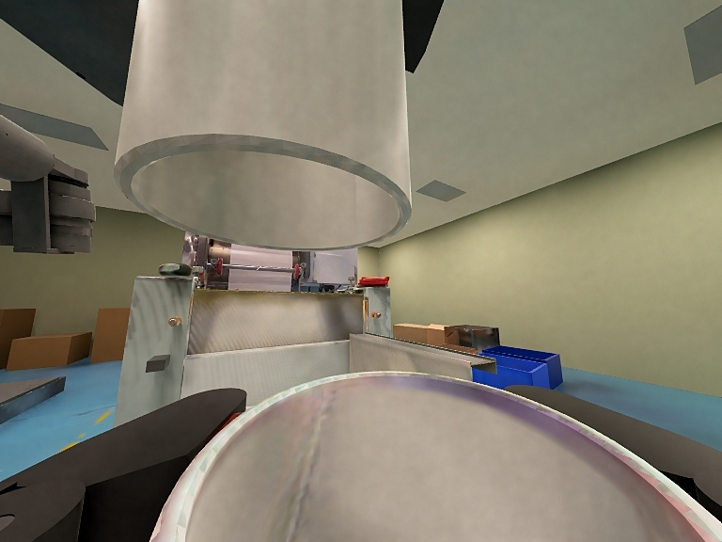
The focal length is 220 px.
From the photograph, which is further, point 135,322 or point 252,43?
point 135,322

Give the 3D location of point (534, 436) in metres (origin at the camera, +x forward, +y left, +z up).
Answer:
(0.061, -0.048, -0.046)

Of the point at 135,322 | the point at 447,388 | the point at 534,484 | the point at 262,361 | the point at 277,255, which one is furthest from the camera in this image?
the point at 277,255

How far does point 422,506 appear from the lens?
0.08 m

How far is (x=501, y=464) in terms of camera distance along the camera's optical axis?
0.07 meters

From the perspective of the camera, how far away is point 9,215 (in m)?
0.34

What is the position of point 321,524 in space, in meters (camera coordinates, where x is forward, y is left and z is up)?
(0.075, 0.014, -0.087)

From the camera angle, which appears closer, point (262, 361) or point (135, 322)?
point (135, 322)

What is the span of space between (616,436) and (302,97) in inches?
4.53

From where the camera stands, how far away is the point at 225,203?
9.5 centimetres

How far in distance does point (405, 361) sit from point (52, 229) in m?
0.60

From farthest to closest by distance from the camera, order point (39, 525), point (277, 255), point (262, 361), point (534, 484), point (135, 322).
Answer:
point (277, 255)
point (262, 361)
point (135, 322)
point (534, 484)
point (39, 525)

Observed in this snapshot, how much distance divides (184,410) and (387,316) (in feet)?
1.73

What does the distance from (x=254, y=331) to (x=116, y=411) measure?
201 millimetres

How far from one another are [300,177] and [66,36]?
0.19 m

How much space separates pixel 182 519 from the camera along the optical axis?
30 millimetres

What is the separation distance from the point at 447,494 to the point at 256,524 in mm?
64

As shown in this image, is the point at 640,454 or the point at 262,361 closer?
the point at 640,454

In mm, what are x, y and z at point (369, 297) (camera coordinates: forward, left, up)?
(561, -23, -68)

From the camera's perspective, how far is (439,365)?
30.3 cm

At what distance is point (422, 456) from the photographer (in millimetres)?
84

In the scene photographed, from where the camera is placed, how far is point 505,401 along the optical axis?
0.226 ft

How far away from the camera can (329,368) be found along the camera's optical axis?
1.600 feet
